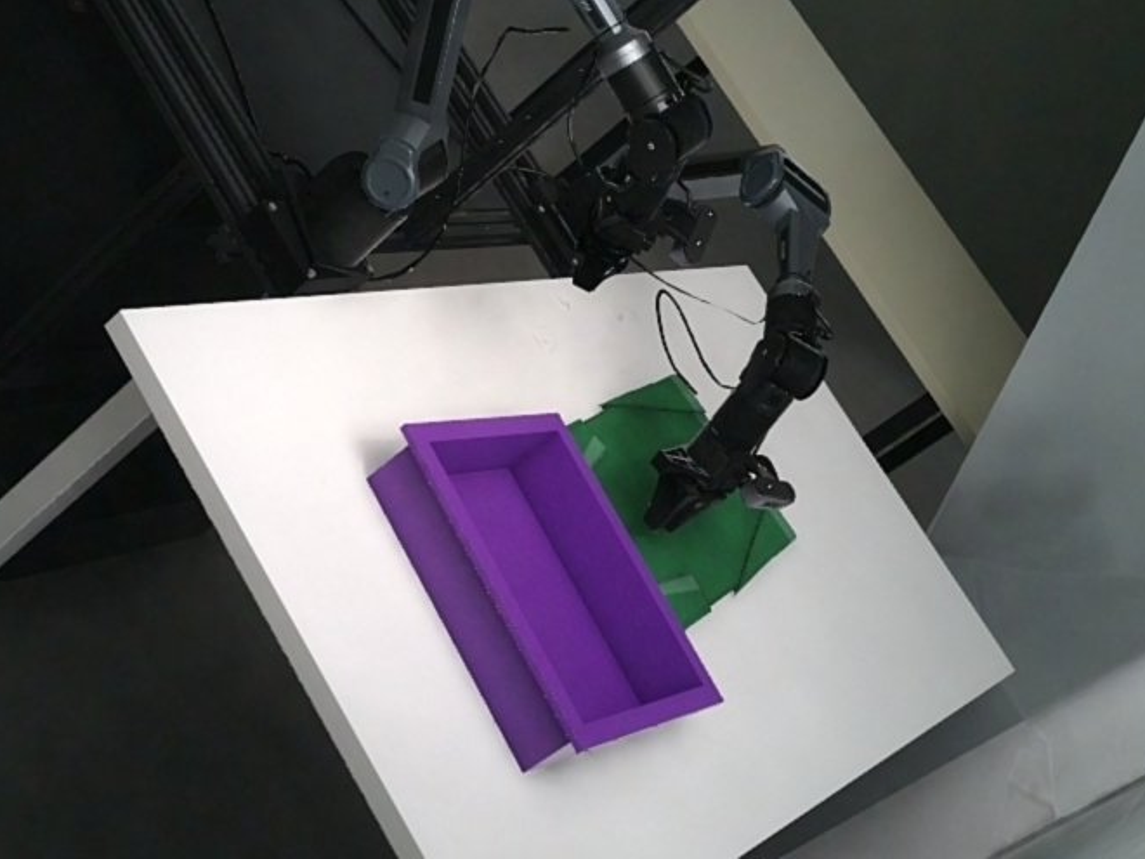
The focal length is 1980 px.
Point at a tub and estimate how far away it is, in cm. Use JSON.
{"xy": [585, 609], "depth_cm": 206.1}
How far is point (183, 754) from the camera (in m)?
2.636
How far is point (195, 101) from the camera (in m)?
2.125
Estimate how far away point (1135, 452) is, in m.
2.803
